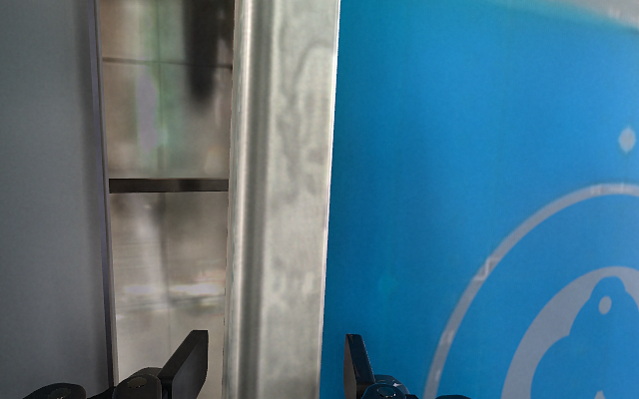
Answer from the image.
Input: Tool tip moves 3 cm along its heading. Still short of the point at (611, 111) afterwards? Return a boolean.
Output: true
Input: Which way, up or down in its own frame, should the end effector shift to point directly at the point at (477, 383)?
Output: down
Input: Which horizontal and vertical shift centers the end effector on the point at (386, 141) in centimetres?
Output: right 4.9 cm / up 9.1 cm
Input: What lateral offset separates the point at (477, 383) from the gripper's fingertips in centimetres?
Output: right 10.5 cm
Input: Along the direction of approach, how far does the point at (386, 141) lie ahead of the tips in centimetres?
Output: 1.6 cm
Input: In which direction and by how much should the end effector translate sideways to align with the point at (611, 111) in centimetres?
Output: right 19.1 cm
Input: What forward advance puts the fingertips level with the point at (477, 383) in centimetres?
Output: 3.6 cm
